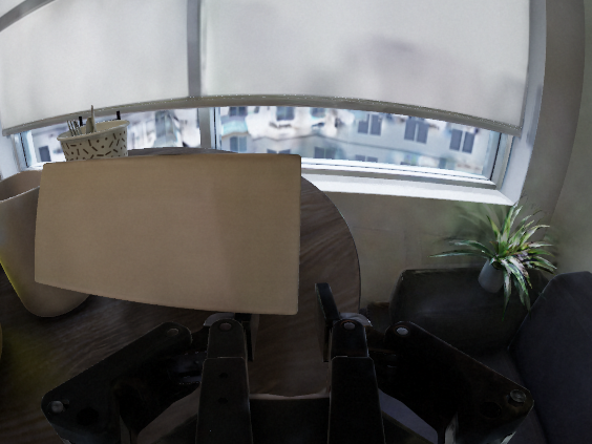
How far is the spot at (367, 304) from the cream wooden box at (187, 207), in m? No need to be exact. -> Straight line: 1.13 m.
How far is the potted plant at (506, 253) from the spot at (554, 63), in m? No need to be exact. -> Straight line: 0.75 m.
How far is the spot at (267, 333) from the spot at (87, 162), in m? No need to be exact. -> Straight line: 0.15 m.
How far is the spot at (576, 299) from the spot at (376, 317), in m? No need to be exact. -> Straight line: 0.76 m.
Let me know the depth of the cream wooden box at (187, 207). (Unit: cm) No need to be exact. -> Somewhere near 10 cm.
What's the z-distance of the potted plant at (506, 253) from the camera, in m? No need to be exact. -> Its depth is about 0.80 m.
